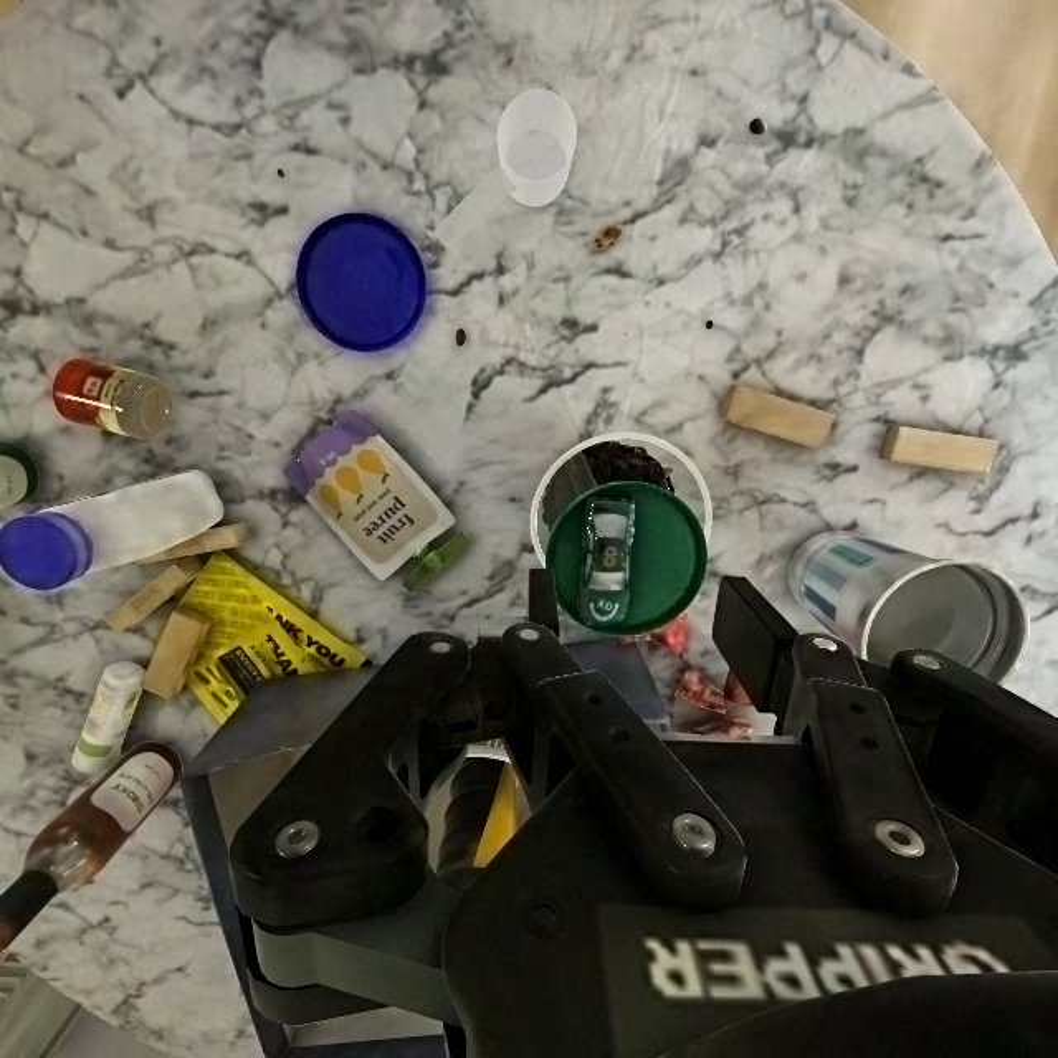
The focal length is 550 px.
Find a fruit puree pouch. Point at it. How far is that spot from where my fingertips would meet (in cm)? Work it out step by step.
Where the fingertips would meet: at (632, 597), depth: about 16.9 cm
Fruit puree pouch: at (376, 480), depth: about 39.2 cm
Forward = object depth - fingertip depth = 39.2 - 16.9 = 22.3 cm
Right of the fingertips: about -13.9 cm
Down from the fingertips: about -5.5 cm
Distance = sqrt(forward^2 + right^2 + down^2) = sqrt(22.3^2 + (-13.9)^2 + (-5.5)^2) = 26.8 cm
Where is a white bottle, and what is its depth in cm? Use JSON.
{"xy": [187, 498], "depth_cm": 36.4}
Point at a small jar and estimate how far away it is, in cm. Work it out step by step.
Position in the image: (98, 400)
Opposite edges: (111, 431), (127, 368)
Apparent size = sqrt((127 - 111)^2 + (431 - 368)^2) = 65 px
Actual size: about 4.3 cm
Distance = focal length * actual size / apparent size = 550 * 4.3 / 65 = 36.4 cm
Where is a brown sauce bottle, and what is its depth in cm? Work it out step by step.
Position in the image: (126, 802)
Opposite edges: (53, 818), (103, 867)
Apparent size = sqrt((103 - 53)^2 + (867 - 818)^2) = 70 px
Actual size: about 4.8 cm
Distance = focal length * actual size / apparent size = 550 * 4.8 / 70 = 37.7 cm
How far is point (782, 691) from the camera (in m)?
0.13
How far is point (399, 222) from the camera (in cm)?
37.4
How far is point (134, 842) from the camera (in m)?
0.50
